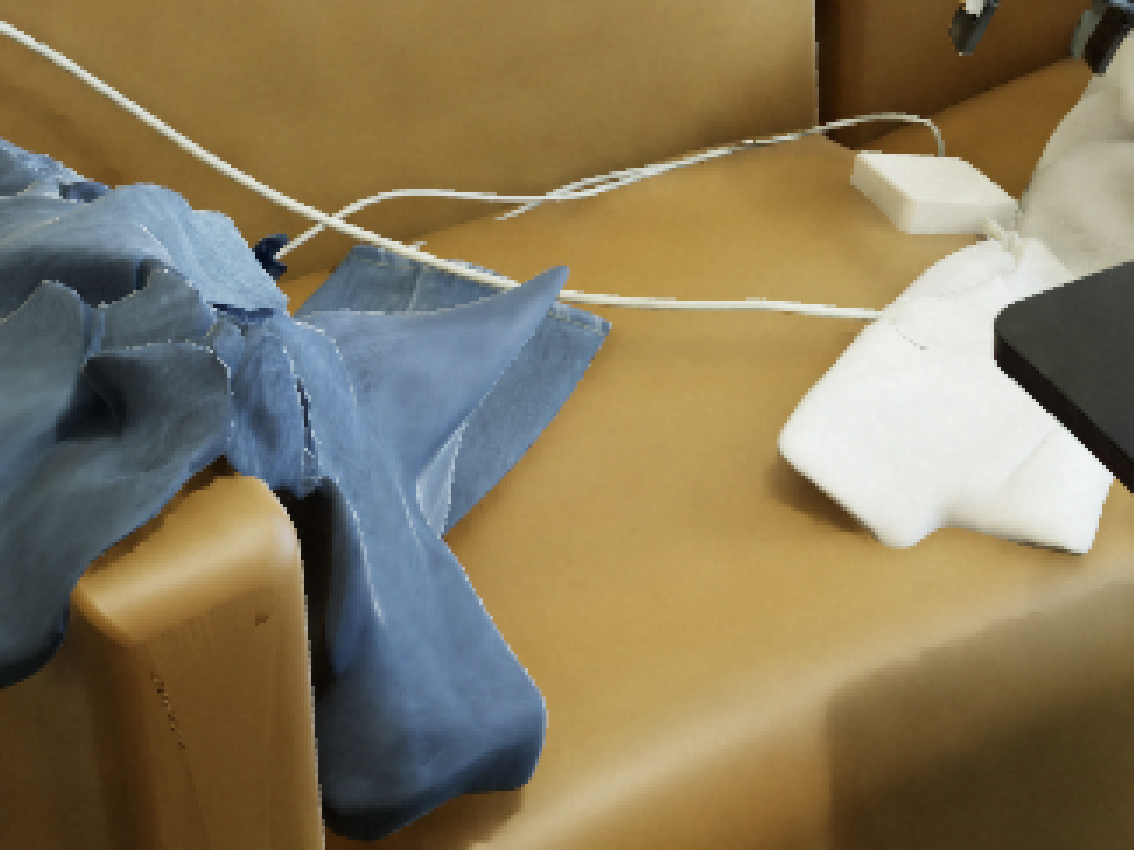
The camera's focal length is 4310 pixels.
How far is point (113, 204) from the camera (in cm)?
194.9
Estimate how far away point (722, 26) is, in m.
2.500
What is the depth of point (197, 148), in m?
2.297
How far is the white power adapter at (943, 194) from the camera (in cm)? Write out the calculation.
True size ≈ 8.2 cm
Edges: (865, 194), (1007, 194)
Apparent size = 1007 - 865 = 142 px
Depth = focal length * true size / apparent size = 4310 * 8.2 / 142 = 248.9 cm
